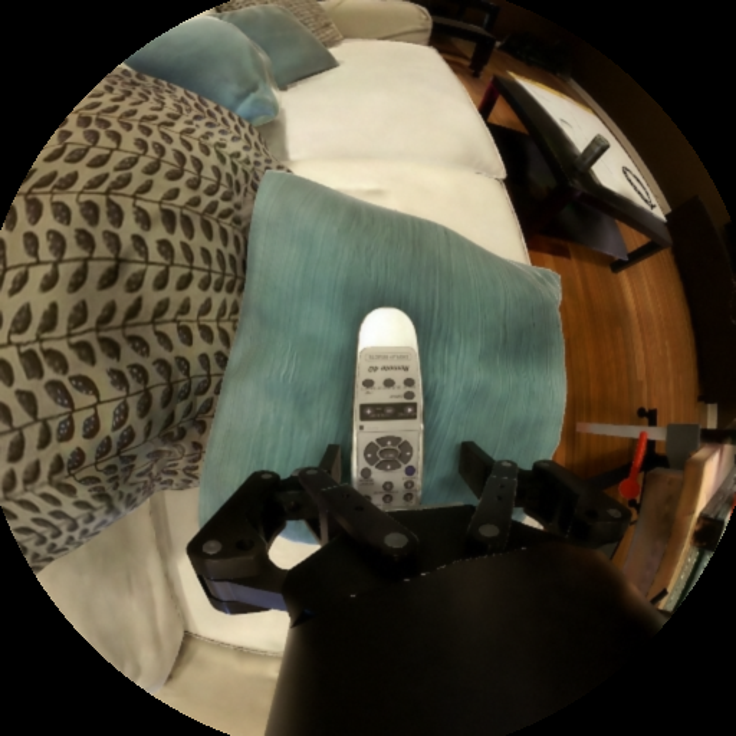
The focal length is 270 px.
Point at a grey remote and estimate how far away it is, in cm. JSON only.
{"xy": [393, 457], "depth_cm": 15.8}
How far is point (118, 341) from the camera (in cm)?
11.6
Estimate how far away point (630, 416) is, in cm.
87.7
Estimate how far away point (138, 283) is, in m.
0.12
